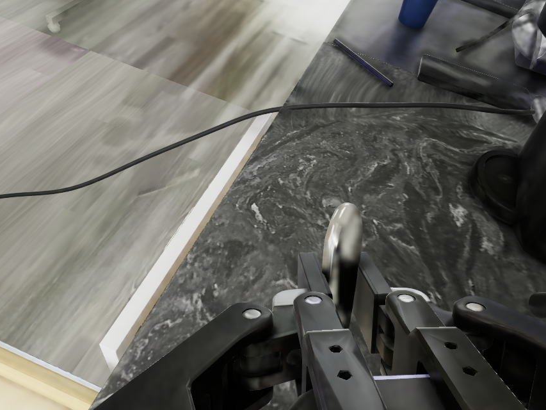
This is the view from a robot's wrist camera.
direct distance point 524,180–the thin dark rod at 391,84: 272 mm.
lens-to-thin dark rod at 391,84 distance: 715 mm.
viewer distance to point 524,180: 555 mm.
